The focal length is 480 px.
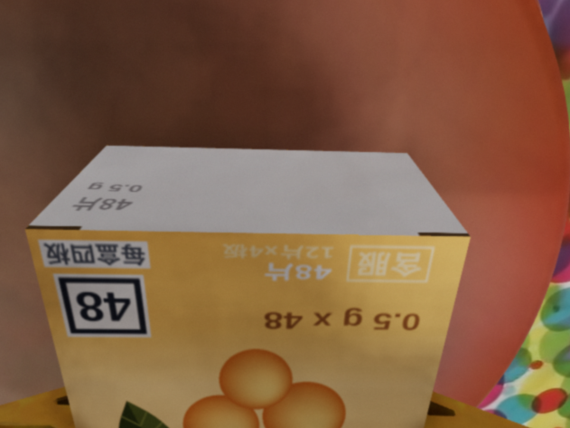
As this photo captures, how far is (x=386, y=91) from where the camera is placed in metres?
0.136

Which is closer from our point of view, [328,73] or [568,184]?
[328,73]

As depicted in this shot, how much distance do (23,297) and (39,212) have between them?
0.035 m

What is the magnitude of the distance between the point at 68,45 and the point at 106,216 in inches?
3.61

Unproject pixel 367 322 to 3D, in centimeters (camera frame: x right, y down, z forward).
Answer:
(1.0, 1.4, 6.0)

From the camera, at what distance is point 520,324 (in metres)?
0.177

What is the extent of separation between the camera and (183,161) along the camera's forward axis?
0.074 m

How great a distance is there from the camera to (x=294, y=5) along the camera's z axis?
126 millimetres

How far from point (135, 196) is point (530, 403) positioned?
0.847 ft

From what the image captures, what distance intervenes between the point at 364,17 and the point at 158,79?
0.058m

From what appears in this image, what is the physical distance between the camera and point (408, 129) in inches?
5.57

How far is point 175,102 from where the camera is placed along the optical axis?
13.6 cm

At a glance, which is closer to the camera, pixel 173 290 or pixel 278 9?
pixel 173 290

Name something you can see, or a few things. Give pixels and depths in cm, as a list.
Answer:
- yellow medicine box [169, 292]: 5.8 cm

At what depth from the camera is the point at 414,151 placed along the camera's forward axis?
0.475 ft

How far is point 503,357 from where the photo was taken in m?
0.184

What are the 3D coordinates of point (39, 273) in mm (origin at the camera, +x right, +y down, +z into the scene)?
(-29, 7, 56)

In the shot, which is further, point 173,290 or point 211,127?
point 211,127
